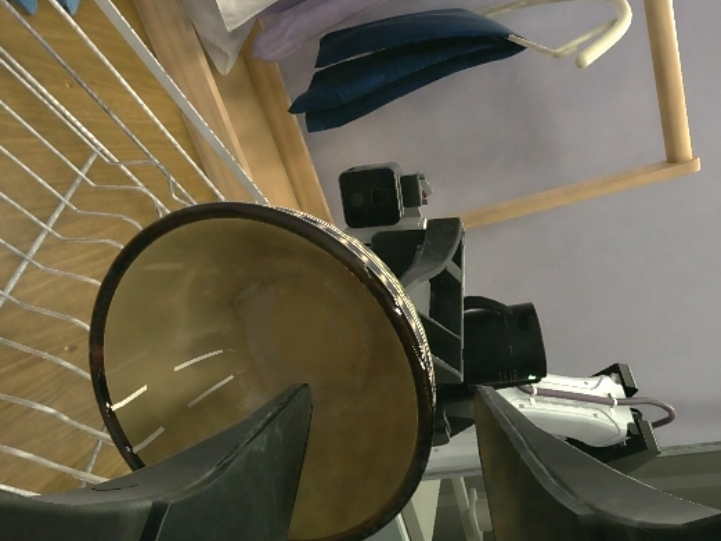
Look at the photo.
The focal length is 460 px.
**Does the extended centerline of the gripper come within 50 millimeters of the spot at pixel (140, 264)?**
No.

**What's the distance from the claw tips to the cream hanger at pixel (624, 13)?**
The gap is 433 millimeters.

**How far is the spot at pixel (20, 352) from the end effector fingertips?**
Around 324 millimeters to the spot at pixel (20, 352).

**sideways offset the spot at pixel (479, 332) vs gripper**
Maybe 62 millimeters to the right.

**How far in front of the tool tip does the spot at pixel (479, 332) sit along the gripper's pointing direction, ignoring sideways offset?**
136 millimeters forward.

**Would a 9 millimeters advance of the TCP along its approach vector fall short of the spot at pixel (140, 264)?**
Yes.

